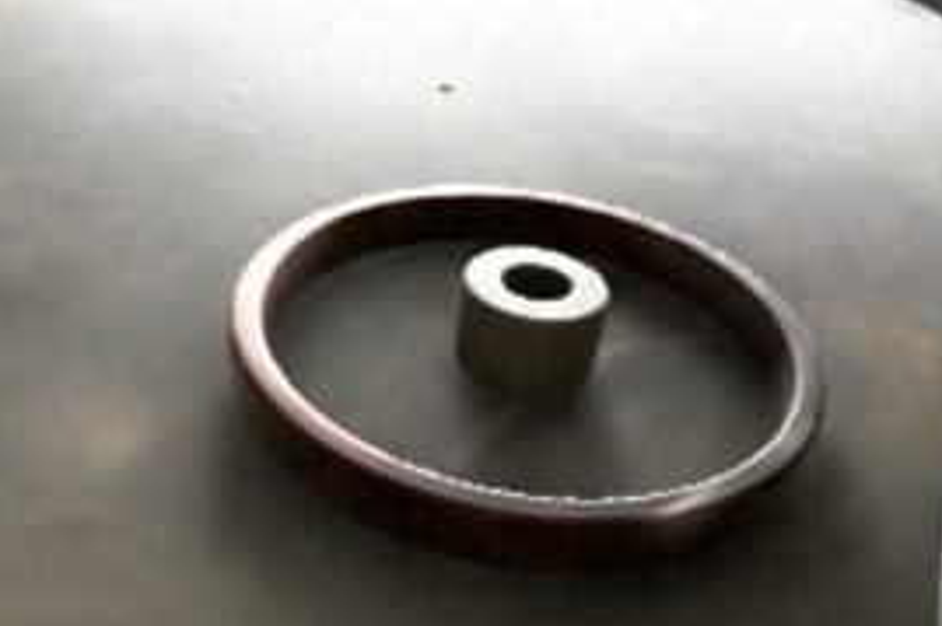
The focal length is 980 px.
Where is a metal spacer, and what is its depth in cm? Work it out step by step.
Position in the image: (537, 354)
Opposite edges: (459, 313), (601, 337)
Size in the image = √((601 - 459)² + (337 - 313)²) = 144 px
Physical size ≈ 1.6 cm
Depth = focal length · physical size / size in the image = 980 · 1.6 / 144 = 10.9 cm
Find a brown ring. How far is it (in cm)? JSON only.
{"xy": [481, 533], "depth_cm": 8.5}
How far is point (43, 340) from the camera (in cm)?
11.2
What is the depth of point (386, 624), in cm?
8.2
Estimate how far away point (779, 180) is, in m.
0.176
